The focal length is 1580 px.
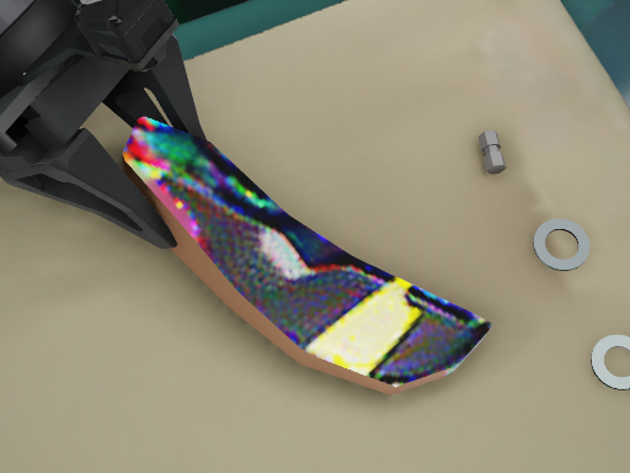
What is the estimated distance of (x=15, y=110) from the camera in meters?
0.633

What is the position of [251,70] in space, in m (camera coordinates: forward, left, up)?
(0.770, 0.031, 0.081)

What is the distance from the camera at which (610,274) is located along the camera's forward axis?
73.6 centimetres

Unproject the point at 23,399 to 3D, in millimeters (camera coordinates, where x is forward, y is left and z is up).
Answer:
(689, 127, -71)

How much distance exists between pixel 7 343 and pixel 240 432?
0.111 metres

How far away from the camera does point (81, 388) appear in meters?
0.693

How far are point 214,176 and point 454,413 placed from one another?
0.491ft

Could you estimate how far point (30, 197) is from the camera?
73.2 cm

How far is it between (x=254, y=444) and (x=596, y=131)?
0.232 m

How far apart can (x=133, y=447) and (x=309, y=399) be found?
0.080 meters

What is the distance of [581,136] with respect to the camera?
2.518ft

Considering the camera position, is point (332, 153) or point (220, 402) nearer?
point (220, 402)

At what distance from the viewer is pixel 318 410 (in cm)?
69.7

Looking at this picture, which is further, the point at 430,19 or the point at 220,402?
the point at 430,19

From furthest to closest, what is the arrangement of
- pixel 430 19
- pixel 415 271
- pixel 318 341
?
pixel 430 19 → pixel 415 271 → pixel 318 341

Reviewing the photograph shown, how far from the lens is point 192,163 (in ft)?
2.226

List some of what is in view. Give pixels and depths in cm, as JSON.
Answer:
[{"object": "light grey ring", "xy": [539, 244], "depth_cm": 73.8}]

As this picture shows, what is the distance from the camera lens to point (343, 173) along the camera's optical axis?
0.749m
